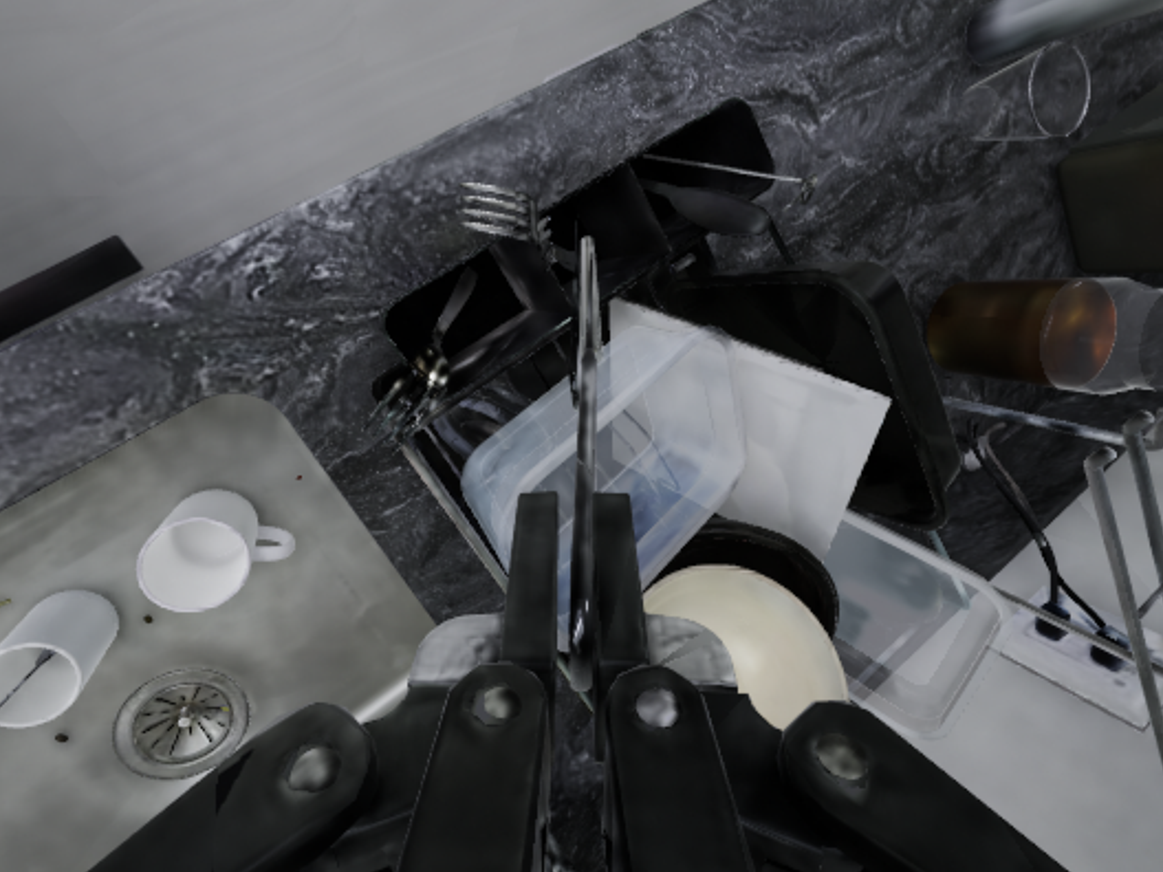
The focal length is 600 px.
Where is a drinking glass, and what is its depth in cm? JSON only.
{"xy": [1014, 100], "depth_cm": 57.9}
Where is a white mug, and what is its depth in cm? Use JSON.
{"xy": [194, 538], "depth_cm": 55.1}
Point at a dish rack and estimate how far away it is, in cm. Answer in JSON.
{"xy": [1153, 516], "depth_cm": 25.0}
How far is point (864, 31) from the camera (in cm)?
58.3
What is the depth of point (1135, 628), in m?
0.259
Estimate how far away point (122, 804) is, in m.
0.567
